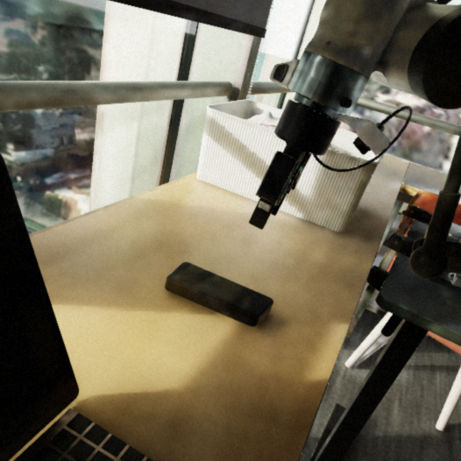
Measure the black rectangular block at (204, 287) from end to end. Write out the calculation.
Physical size ≈ 13.9 cm
Edge pixels: (170, 273), (266, 314)
Size in pixels = √((266 - 170)² + (314 - 273)²) = 104 px
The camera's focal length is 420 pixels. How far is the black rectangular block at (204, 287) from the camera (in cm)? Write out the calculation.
Distance = focal length · physical size / size in pixels = 420 · 13.9 / 104 = 56.1 cm
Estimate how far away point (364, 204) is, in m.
1.123
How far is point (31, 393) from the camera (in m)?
0.341
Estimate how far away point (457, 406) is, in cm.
169.6
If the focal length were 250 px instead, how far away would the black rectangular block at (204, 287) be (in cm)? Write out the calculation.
Distance = focal length · physical size / size in pixels = 250 · 13.9 / 104 = 33.4 cm
